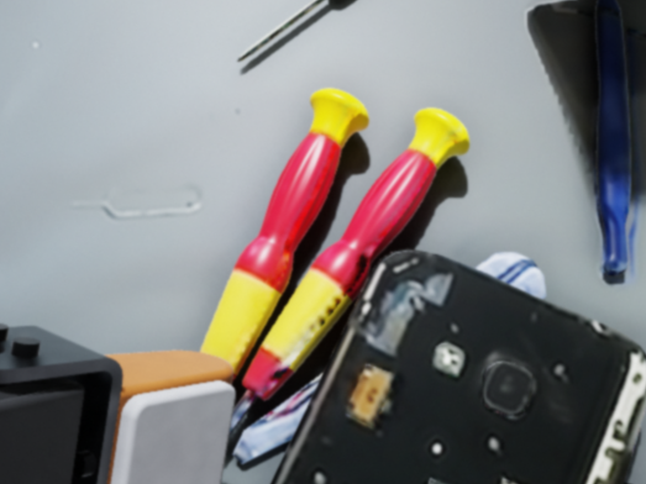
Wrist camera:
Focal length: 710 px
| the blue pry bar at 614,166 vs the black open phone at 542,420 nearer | the black open phone |
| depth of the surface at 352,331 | 17 centimeters |
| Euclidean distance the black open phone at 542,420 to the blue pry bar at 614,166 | 7 centimeters |
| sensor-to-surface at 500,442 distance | 16 centimeters |
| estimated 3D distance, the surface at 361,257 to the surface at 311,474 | 5 centimeters |
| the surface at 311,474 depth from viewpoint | 16 centimeters |
